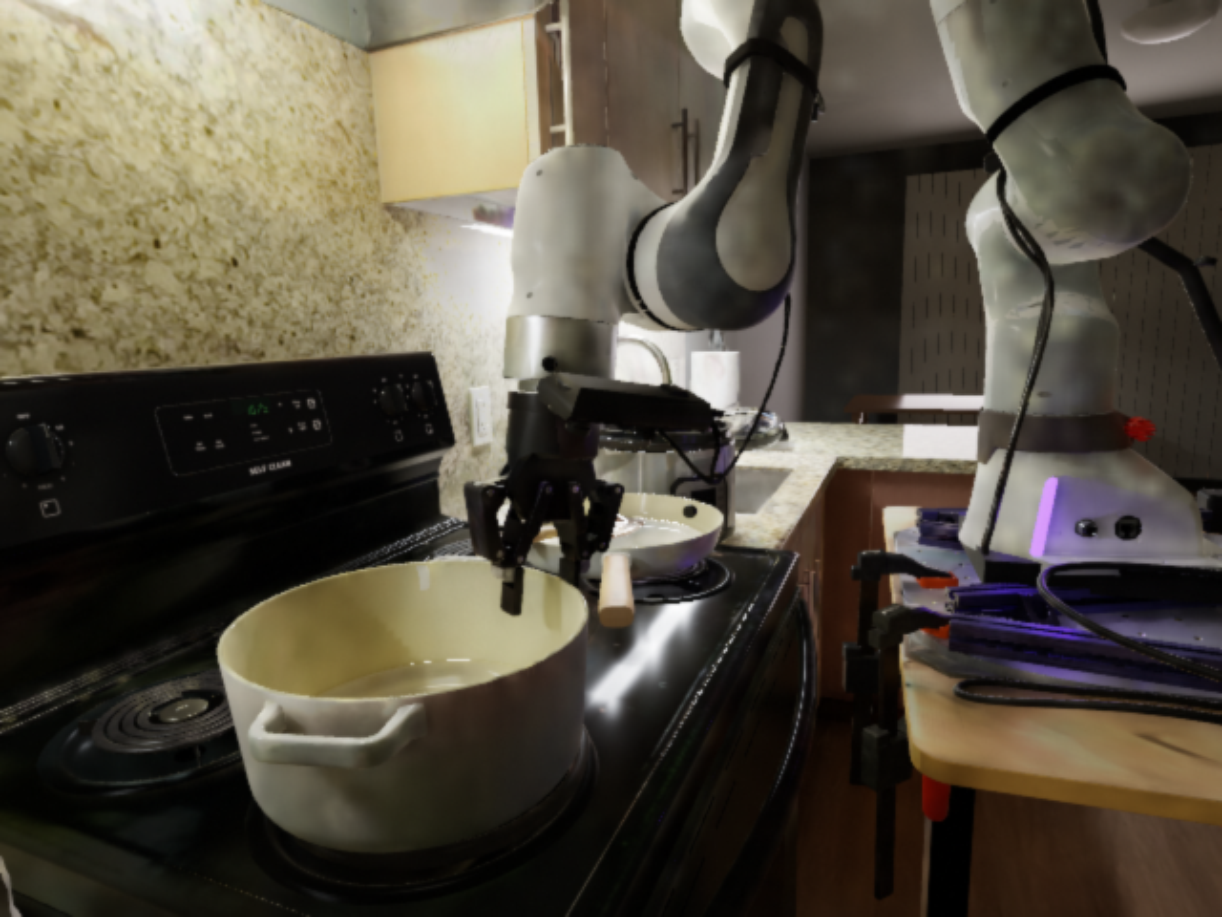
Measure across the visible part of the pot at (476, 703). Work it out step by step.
True span: about 20.3 cm
Edges: (239, 740), (585, 670)
Span in the image = sqrt((585 - 239)^2 + (740 - 670)^2) = 353 px
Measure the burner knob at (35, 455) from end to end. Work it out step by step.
True span: about 4.3 cm
Edges: (35, 426), (35, 475)
Span in the image = 475 - 426 = 49 px
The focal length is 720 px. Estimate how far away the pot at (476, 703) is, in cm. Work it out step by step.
Distance from the camera = focal length * true span / span in the image = 720 * 20.3 / 353 = 41.4 cm
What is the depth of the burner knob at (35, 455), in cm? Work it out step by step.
Distance from the camera = focal length * true span / span in the image = 720 * 4.3 / 49 = 63.2 cm
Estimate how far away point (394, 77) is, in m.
1.134
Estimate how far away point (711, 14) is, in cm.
55.1
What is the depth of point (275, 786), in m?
0.420
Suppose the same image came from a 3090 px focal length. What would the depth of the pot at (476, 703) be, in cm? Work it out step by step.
Distance from the camera = focal length * true span / span in the image = 3090 * 20.3 / 353 = 177.7 cm
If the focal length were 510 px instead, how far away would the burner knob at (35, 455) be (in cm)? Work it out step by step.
Distance from the camera = focal length * true span / span in the image = 510 * 4.3 / 49 = 44.8 cm
